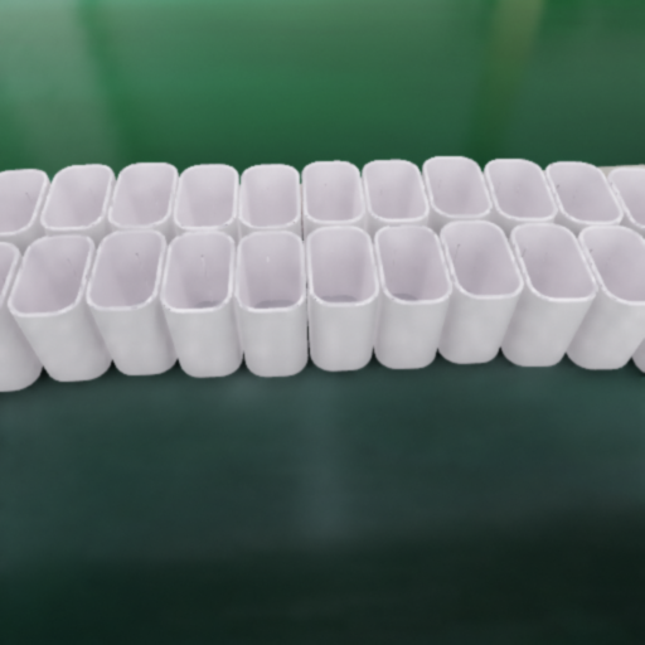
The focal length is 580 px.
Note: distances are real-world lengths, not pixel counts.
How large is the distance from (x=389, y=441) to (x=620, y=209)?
0.142 meters

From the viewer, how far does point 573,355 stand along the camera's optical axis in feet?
0.808

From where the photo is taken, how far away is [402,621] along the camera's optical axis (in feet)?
0.603

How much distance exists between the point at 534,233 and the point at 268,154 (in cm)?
17.9

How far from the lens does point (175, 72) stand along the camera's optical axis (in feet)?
1.394

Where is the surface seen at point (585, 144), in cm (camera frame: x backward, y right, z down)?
(-36.8, 16.7, -11.3)

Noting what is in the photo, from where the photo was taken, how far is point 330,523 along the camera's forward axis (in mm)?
204

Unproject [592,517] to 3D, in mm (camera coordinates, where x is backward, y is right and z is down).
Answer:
(-206, 96, 69)

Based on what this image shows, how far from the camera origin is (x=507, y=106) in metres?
0.397

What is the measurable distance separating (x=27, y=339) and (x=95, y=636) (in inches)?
4.51

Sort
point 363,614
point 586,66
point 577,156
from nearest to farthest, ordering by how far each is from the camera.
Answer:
point 363,614 < point 577,156 < point 586,66

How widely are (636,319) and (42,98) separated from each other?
1.284ft

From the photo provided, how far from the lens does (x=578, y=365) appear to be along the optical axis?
0.249 m

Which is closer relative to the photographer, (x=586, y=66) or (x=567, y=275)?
(x=567, y=275)

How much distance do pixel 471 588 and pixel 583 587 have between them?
3.7 centimetres

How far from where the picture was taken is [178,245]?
238 millimetres

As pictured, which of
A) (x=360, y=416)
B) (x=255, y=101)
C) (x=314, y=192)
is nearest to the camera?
(x=360, y=416)

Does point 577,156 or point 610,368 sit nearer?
point 610,368

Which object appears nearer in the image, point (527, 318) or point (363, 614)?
point (363, 614)

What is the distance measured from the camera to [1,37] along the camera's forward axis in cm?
46.1

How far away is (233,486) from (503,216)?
15.6 cm

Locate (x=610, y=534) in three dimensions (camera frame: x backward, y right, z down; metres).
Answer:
(-0.202, 0.100, 0.074)

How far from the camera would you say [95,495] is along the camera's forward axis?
210 mm
